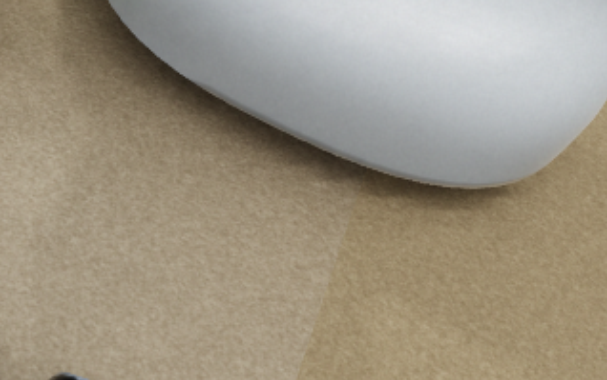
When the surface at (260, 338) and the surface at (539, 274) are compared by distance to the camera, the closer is the surface at (260, 338).
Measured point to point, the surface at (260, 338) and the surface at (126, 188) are 20.1 cm apart.
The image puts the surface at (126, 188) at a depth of 111.0 cm.
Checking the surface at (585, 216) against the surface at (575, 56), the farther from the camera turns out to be the surface at (585, 216).
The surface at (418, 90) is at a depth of 109.7 cm.
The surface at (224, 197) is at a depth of 114.9 cm.
